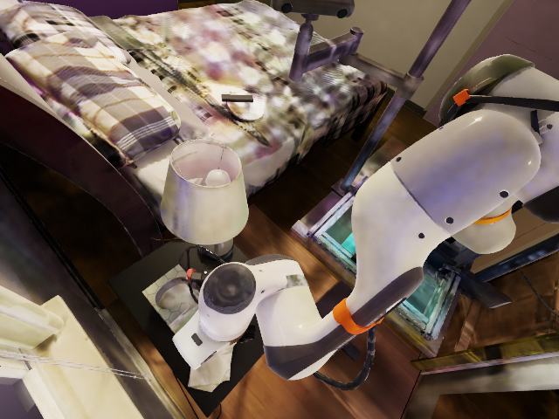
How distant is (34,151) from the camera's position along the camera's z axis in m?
0.517

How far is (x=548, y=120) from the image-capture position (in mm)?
265

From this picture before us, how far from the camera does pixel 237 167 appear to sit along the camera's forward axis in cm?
65.1

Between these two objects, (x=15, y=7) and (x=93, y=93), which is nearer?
(x=93, y=93)

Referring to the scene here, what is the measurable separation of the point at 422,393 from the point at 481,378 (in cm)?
35.6

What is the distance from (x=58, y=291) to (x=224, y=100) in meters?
1.077

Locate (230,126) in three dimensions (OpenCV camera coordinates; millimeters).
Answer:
(-248, -418, 1305)

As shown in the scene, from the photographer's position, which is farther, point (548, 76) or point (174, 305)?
point (174, 305)

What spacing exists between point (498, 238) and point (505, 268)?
41.4 centimetres

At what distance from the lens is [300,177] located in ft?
6.971

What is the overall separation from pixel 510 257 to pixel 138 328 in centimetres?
155.4

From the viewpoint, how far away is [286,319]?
0.368 m

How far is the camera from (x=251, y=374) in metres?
1.271

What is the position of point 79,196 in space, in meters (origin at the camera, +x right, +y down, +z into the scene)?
(-1.247, -0.079, 1.625)

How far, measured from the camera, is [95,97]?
3.274 ft

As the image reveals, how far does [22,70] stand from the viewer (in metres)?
0.999

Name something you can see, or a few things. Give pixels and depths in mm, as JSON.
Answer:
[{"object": "remote control", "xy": [231, 98], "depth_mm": 1376}, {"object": "white disc", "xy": [256, 111], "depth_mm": 1384}, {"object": "table lamp", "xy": [210, 218], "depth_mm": 593}]

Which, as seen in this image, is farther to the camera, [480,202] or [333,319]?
[333,319]
